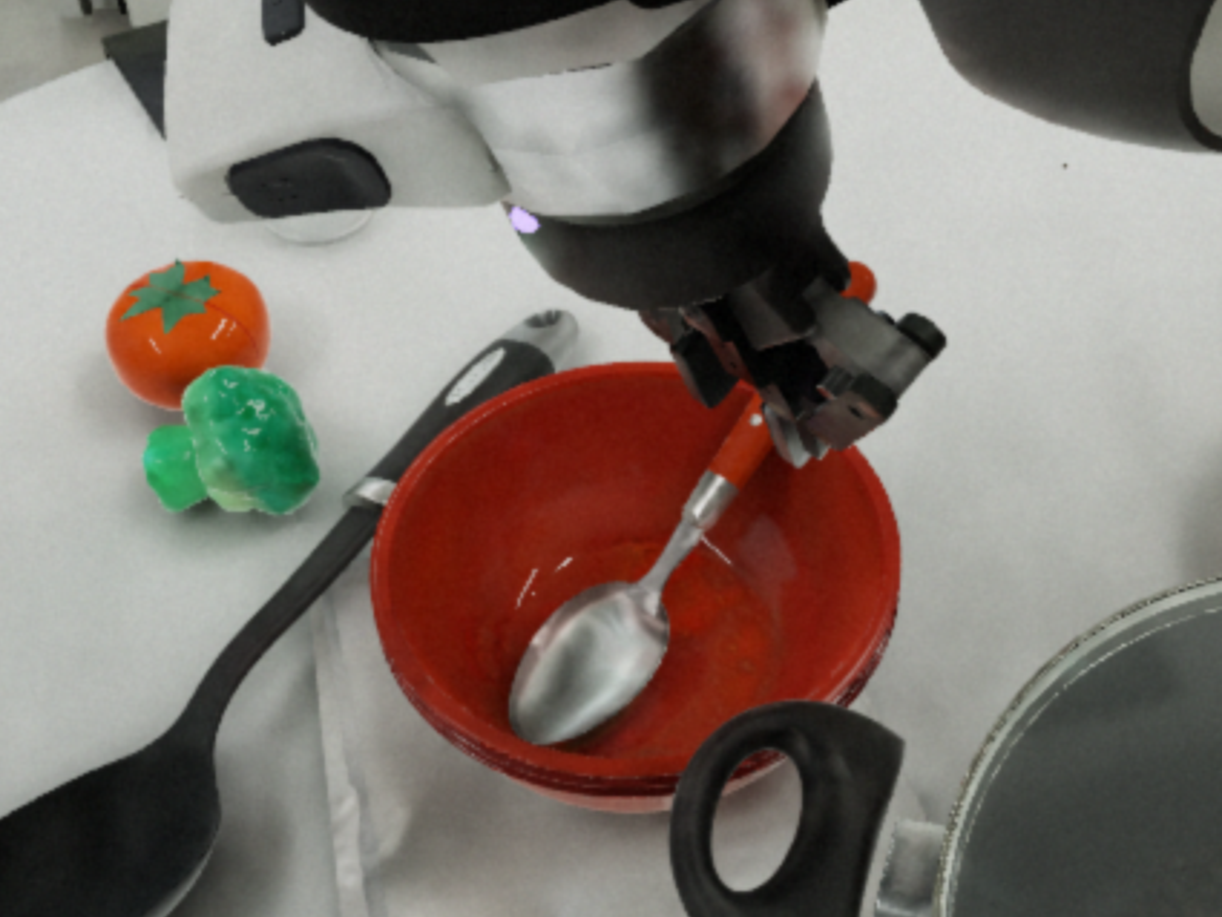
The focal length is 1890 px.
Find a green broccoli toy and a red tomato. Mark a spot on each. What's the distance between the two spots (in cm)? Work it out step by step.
Green broccoli toy: pixel (240, 461), depth ≈ 63.9 cm
Red tomato: pixel (231, 323), depth ≈ 68.8 cm
Gap across the image ≈ 5.0 cm
Depth gap = 68.8 - 63.9 = 4.9 cm
Distance = sqrt(gap across the image^2 + depth gap^2) = sqrt(5.0^2 + 4.9^2) = 7.0 cm
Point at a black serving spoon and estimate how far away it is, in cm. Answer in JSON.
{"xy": [21, 869], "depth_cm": 55.8}
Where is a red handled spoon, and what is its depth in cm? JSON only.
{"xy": [631, 639], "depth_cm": 60.8}
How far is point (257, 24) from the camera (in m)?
0.36
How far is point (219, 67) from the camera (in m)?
0.36
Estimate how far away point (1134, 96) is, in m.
0.25
